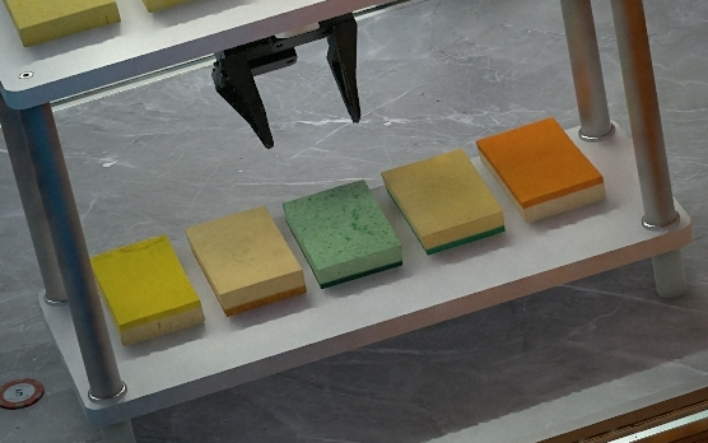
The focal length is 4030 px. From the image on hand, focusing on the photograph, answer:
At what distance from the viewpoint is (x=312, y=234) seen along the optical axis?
3212 millimetres

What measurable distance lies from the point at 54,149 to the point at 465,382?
394mm

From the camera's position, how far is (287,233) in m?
3.259

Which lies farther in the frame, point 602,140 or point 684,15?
point 684,15

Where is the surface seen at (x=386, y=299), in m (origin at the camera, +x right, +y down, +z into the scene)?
(0.025, 0.061, 3.147)

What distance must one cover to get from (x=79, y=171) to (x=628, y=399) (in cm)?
65.7

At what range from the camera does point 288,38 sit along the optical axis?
3.275 meters

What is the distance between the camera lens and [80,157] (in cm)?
355.7

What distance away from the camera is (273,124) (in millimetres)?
3549

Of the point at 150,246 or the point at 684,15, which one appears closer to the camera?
the point at 150,246

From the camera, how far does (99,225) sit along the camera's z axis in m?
3.450

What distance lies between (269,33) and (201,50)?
0.052m

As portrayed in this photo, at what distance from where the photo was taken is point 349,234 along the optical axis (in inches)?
126.09

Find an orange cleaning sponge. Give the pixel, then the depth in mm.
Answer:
(554, 164), 3237 mm

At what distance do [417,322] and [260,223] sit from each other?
18.0 centimetres

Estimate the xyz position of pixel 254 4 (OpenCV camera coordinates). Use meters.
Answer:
(-0.074, -0.161, 2.995)

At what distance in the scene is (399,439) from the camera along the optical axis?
10.176ft
